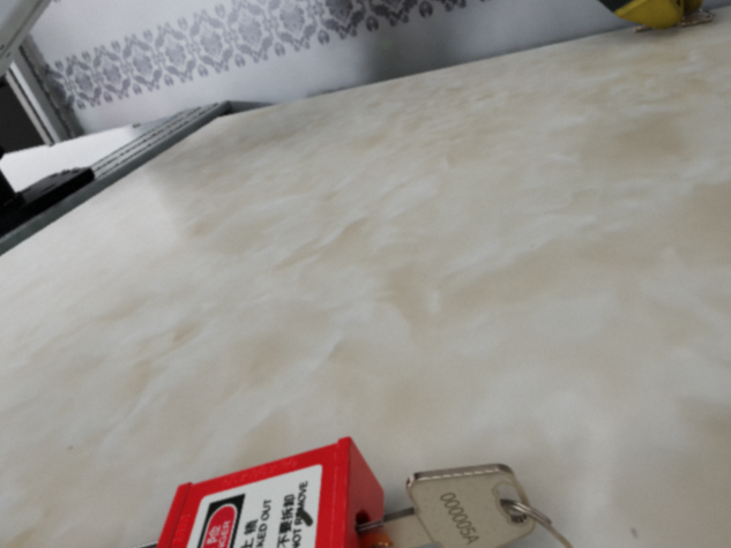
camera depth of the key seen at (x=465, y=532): 10.6 centimeters.
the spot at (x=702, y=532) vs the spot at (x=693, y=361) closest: The spot at (x=702, y=532).
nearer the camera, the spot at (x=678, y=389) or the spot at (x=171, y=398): The spot at (x=678, y=389).
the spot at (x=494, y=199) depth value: 25.4 centimeters.
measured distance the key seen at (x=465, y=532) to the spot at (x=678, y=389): 6.9 centimeters.
